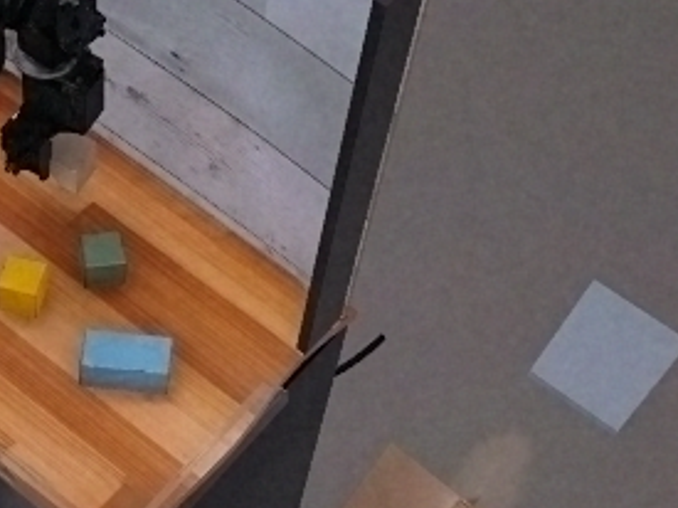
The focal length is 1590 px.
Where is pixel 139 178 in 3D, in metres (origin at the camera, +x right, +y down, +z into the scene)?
(-0.150, -0.056, 1.183)

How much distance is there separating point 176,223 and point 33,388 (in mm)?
172

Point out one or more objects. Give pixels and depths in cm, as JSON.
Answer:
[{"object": "yellow cube", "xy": [28, 277], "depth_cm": 108.4}, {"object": "green cube", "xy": [94, 250], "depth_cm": 110.6}, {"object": "blue block", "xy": [129, 373], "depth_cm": 105.9}]

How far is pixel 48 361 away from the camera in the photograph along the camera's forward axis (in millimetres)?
1084

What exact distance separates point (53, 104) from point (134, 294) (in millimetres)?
167

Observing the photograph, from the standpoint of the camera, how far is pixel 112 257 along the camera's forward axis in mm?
1104

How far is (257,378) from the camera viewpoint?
1099 mm

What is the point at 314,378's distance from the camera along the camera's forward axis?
3.826 ft

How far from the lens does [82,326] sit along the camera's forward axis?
1103mm

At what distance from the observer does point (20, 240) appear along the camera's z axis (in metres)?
1.14

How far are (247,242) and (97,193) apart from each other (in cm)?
11.8

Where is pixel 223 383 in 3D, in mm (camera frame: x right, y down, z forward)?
(-80, 89, 1093)

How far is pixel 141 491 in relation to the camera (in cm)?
103.8

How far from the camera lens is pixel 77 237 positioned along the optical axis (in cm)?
114.5
